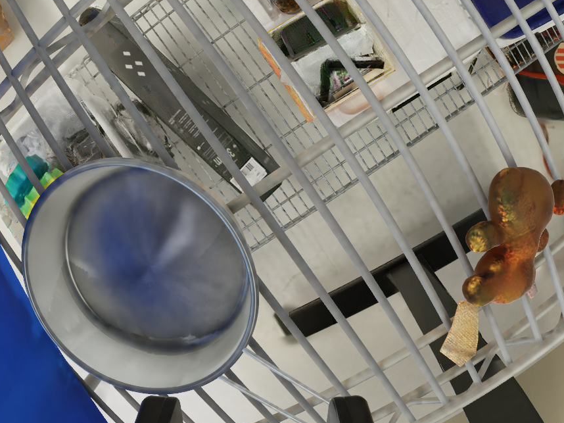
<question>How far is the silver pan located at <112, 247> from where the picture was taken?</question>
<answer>Approximately 15.9 cm.</answer>
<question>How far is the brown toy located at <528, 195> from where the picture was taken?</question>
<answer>Approximately 12.5 cm.</answer>
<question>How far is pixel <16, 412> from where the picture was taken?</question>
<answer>Approximately 12.3 cm.</answer>
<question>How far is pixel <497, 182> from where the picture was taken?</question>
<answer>Approximately 13.1 cm.</answer>
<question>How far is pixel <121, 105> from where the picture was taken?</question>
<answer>Approximately 68.7 cm.</answer>
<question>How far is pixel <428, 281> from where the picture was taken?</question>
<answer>Approximately 16.1 cm.</answer>
